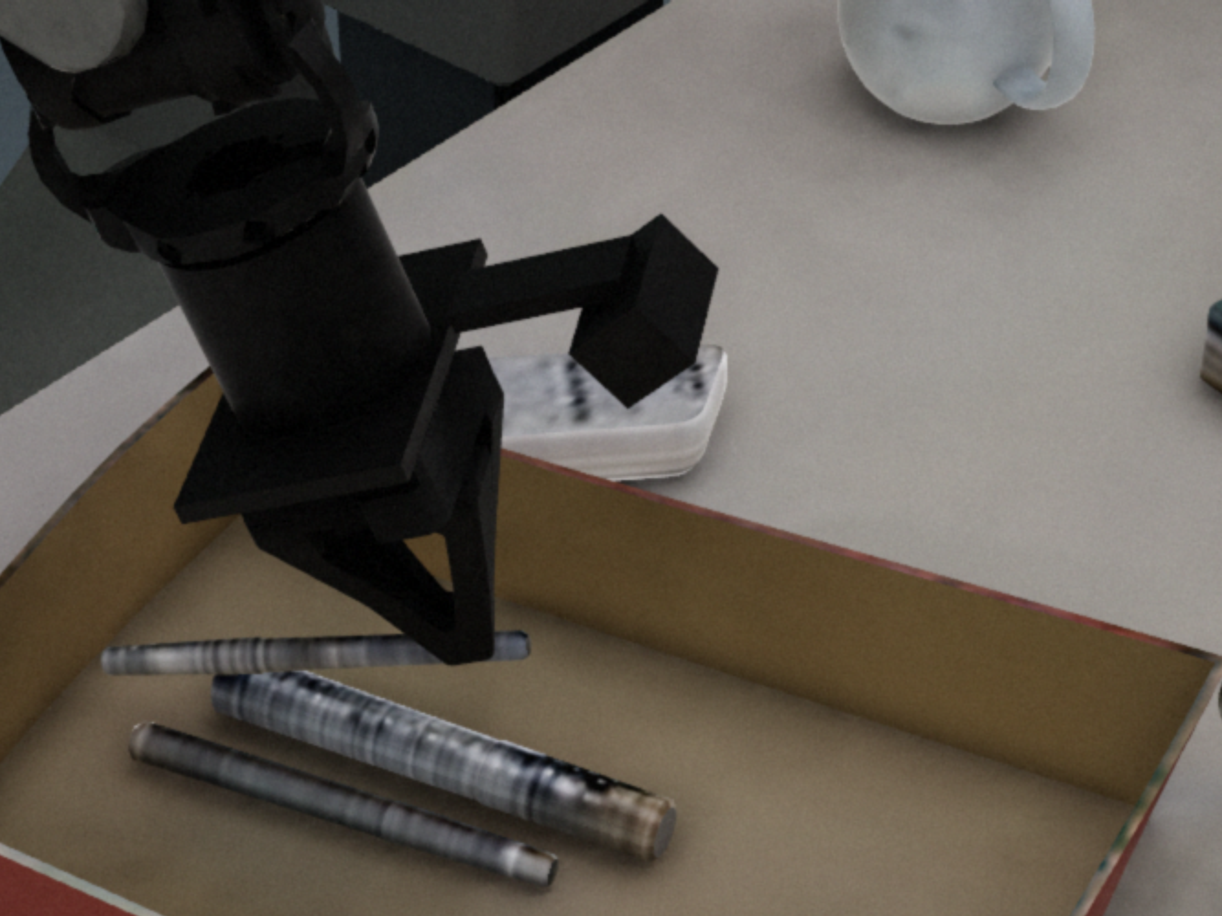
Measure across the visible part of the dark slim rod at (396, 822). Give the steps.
Actual span ≈ 14.2 cm
Endpoints: (130, 736), (556, 874)
Span in the image = sqrt((556 - 130)^2 + (874 - 736)^2) = 448 px
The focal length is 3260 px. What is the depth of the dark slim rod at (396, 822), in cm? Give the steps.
Distance = focal length * actual span / span in the image = 3260 * 14.2 / 448 = 103.3 cm
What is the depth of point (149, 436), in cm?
102.9
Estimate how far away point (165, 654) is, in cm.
94.3
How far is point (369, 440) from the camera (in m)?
0.834
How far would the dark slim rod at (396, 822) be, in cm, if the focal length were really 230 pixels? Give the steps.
Distance = focal length * actual span / span in the image = 230 * 14.2 / 448 = 7.3 cm
